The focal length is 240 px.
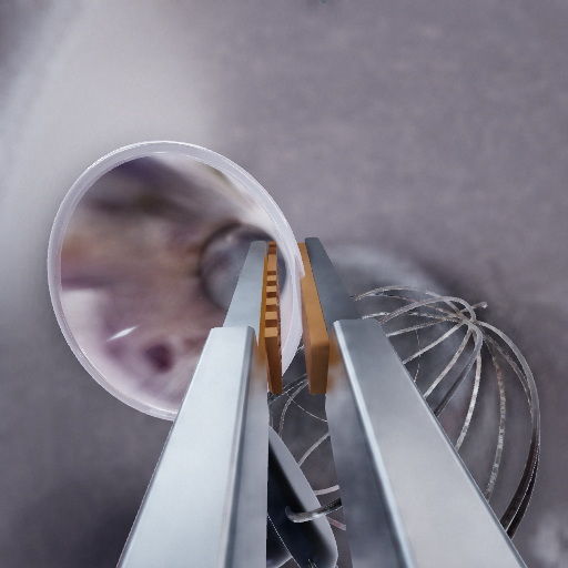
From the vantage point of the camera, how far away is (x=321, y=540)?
7.5 cm

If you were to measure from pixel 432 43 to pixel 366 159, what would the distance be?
0.047m

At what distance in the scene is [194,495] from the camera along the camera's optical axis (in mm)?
19

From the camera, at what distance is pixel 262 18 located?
6.5 centimetres

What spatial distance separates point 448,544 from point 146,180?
8.4 centimetres

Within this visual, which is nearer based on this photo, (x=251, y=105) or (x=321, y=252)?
(x=321, y=252)

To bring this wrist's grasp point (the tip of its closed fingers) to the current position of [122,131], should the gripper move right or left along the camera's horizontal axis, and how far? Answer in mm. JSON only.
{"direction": "left", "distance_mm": 50}

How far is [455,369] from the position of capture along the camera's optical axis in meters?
0.144

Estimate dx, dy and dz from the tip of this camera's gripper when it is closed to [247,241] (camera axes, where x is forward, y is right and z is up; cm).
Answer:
(3.6, -1.7, 1.3)

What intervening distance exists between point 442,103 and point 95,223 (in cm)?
12.1

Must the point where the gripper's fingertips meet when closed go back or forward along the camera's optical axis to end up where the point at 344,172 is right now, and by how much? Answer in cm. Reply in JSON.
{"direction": "forward", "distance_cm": 5.2}

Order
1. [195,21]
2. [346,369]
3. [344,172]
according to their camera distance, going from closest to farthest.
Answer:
[346,369] → [195,21] → [344,172]

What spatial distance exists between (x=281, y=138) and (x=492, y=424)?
176 millimetres

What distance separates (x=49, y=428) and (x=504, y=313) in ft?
0.669

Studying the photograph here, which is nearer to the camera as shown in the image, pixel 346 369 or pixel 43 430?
pixel 346 369

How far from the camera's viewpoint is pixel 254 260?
6.0cm

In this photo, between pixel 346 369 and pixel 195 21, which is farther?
pixel 195 21

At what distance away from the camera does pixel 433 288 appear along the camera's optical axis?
14.9 cm

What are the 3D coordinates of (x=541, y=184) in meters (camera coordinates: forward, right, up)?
(0.091, 0.097, 0.037)

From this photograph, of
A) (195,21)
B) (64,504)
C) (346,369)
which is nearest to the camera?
(346,369)

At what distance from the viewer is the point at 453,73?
77 millimetres

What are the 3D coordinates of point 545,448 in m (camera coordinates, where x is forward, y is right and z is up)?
(0.108, 0.117, -0.073)

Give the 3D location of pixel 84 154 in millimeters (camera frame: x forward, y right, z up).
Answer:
(72, -59, 38)

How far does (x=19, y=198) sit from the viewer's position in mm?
66

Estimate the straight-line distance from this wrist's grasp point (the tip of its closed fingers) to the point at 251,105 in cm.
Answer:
6.1

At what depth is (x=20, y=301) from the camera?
7.5 centimetres

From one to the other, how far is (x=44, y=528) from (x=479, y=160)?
0.663ft
